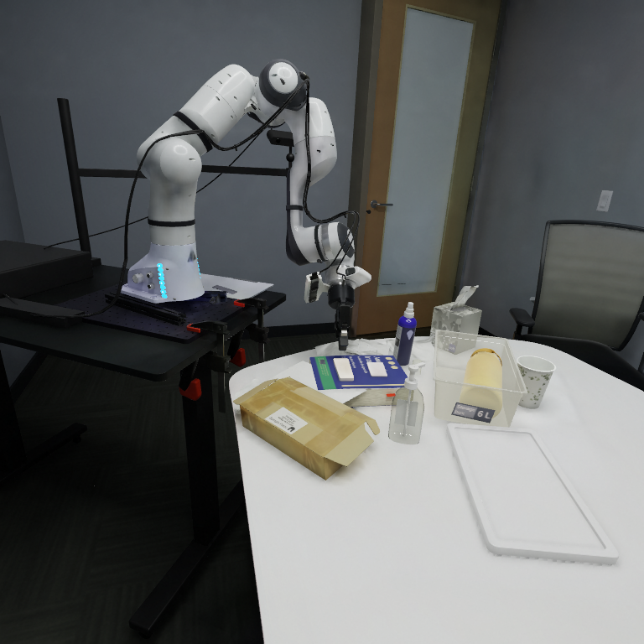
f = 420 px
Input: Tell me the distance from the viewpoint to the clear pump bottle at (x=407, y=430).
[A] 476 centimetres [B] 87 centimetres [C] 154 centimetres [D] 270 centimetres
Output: B
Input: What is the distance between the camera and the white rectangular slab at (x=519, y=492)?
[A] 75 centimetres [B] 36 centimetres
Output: A
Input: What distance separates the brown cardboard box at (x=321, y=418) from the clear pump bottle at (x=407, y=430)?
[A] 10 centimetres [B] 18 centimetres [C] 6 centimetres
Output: B
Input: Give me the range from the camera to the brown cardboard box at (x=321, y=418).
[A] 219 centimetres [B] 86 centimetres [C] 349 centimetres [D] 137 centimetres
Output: B
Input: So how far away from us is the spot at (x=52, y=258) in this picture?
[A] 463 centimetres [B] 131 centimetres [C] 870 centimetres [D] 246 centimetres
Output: B
